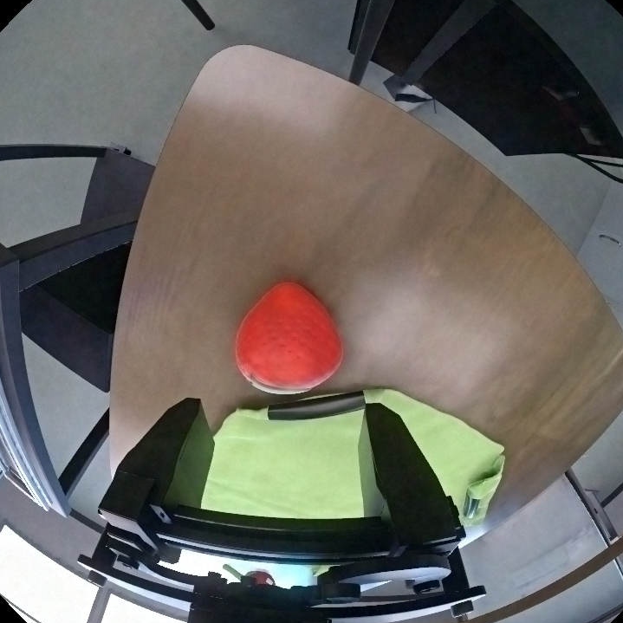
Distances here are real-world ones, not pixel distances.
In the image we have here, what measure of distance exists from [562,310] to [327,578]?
0.589 feet

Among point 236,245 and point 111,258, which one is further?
point 111,258

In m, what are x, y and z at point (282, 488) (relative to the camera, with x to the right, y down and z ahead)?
(-0.022, 0.133, 0.193)

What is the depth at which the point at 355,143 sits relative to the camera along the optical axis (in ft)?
0.342

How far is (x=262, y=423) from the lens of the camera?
0.530ft

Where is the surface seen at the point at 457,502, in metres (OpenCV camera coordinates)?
(0.134, 0.177, 0.207)

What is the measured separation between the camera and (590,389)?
0.509ft

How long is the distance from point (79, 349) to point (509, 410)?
2.152 feet

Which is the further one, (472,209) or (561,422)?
(561,422)

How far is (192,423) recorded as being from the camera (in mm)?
81

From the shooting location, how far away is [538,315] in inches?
5.18

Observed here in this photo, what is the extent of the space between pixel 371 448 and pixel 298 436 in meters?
0.105

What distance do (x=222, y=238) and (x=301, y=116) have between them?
0.204 ft

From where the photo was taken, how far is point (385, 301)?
0.132 m

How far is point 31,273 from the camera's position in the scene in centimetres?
15.4

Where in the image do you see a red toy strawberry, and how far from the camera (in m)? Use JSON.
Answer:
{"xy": [271, 350], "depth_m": 0.105}

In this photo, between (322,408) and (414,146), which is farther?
(322,408)

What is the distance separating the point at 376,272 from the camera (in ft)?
0.415
